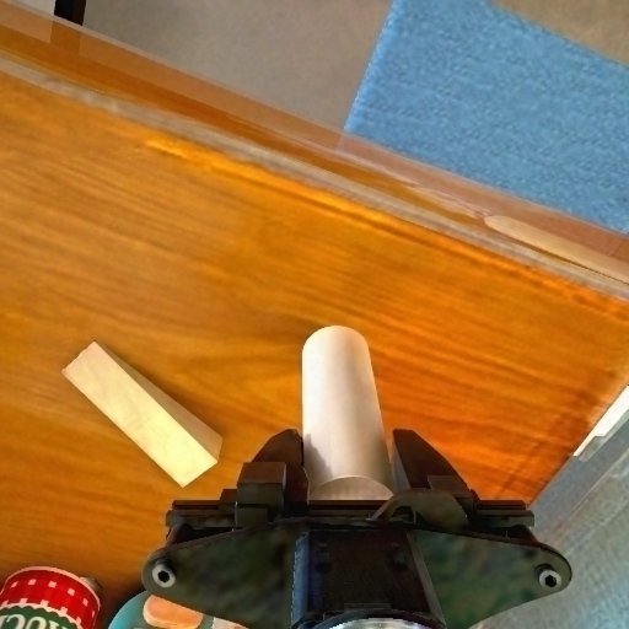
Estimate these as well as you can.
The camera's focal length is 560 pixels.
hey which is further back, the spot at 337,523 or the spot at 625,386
The spot at 625,386
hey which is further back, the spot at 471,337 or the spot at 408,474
The spot at 471,337
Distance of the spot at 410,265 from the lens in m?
0.269 metres
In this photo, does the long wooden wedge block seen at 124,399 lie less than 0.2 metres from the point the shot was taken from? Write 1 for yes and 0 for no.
0
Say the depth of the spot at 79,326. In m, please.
0.286 metres
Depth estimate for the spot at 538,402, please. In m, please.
0.310 metres
